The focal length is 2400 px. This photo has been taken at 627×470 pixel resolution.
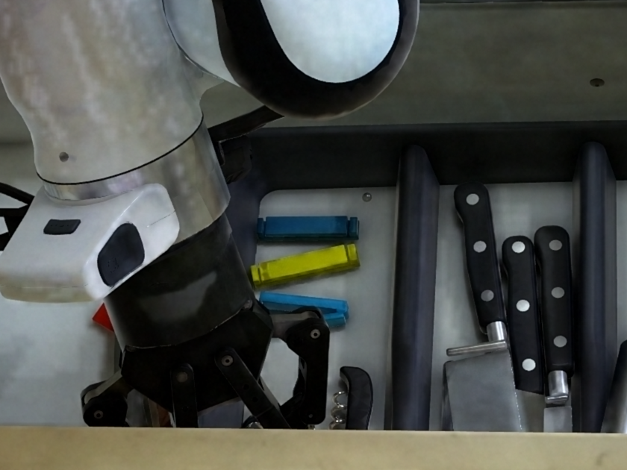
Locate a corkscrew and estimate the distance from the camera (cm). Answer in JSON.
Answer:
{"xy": [363, 391], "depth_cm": 139.6}

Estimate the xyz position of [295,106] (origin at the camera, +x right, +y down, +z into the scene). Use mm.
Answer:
(-9, -61, 1130)

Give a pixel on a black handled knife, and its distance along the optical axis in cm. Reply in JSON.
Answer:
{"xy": [522, 336], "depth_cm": 139.5}

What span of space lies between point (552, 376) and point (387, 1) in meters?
0.332

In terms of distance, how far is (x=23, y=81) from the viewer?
3.831 ft

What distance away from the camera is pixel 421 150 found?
1444 mm

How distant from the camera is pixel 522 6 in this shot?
1.358 metres

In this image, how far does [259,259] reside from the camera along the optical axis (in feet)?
4.802

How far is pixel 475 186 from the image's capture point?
4.755 ft

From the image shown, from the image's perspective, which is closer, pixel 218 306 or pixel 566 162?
pixel 218 306

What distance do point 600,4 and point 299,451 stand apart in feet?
1.094

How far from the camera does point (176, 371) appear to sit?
1.251m

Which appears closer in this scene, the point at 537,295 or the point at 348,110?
the point at 348,110

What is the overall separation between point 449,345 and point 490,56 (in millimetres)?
172

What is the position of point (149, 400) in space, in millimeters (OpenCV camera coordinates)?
(-97, 98, 1423)

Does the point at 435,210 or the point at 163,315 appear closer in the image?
the point at 163,315

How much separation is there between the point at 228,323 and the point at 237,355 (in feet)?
0.059

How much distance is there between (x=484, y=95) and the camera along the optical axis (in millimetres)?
1442

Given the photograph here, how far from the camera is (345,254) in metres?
1.445
